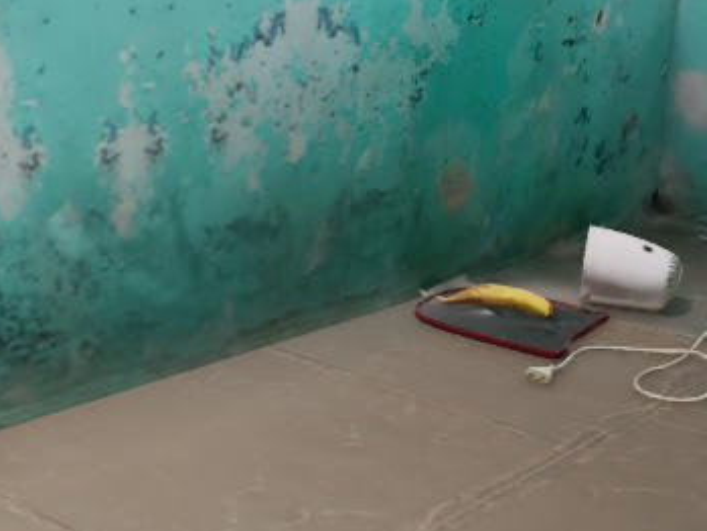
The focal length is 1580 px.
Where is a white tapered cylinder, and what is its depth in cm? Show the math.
Pixel: (614, 264)
Edge pixels: (583, 262), (680, 278)
Span in the image = sqrt((680 - 583)^2 + (278 - 262)^2) = 98 px
Actual span ≈ 14.3 cm
Distance = focal length * actual span / span in the image = 1580 * 14.3 / 98 = 230.6 cm
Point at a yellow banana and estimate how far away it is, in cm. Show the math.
Pixel: (531, 302)
Edge pixels: (458, 292), (550, 304)
Span in the image = sqrt((550 - 458)^2 + (304 - 292)^2) = 93 px
Actual span ≈ 13.9 cm
Distance = focal length * actual span / span in the image = 1580 * 13.9 / 93 = 236.2 cm
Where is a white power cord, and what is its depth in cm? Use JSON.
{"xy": [539, 371], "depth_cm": 208.7}
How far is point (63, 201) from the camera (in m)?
1.913
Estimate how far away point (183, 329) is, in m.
2.099
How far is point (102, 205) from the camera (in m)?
1.956
